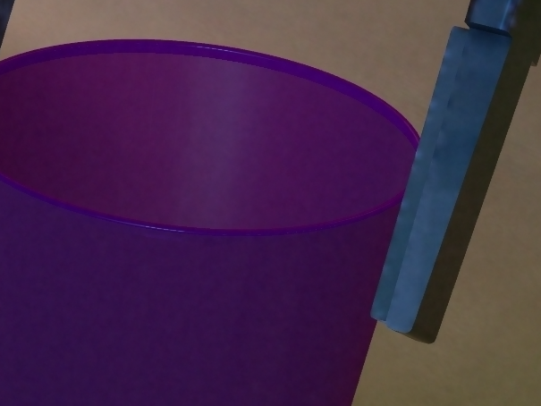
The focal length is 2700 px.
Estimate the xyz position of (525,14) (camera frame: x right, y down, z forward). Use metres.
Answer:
(0.040, -0.030, 0.428)

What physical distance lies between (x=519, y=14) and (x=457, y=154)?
0.94 inches

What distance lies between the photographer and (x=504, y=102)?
0.434 metres

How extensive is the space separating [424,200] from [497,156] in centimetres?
2.2

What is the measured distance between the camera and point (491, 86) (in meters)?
0.425

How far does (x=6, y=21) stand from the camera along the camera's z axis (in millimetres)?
466

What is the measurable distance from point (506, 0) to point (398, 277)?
0.046 m

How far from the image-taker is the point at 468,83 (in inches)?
16.77

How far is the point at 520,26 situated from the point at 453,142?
0.022 metres

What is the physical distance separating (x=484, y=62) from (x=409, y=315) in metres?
0.042

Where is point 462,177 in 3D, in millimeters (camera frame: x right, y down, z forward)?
(30, -4, 424)

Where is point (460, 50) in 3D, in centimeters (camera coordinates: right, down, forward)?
(3.0, -2.4, 42.8)

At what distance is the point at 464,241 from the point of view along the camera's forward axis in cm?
43.8

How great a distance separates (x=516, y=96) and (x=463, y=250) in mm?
27

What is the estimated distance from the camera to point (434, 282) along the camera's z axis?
427 mm

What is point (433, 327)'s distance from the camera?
0.436m

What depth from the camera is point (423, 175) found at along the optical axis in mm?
426

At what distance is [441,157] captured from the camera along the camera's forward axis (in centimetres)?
42.5
